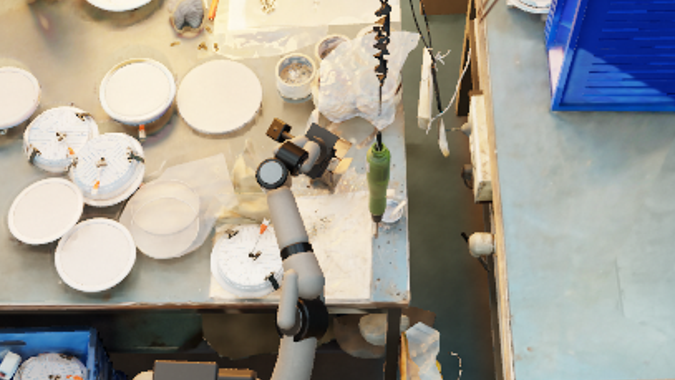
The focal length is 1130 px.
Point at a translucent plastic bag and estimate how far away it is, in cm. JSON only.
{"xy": [156, 214], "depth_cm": 245.7}
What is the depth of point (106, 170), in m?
2.501
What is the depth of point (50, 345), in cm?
266.7
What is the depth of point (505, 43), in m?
2.631
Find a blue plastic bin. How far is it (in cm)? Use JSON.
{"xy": [621, 19], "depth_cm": 225.6}
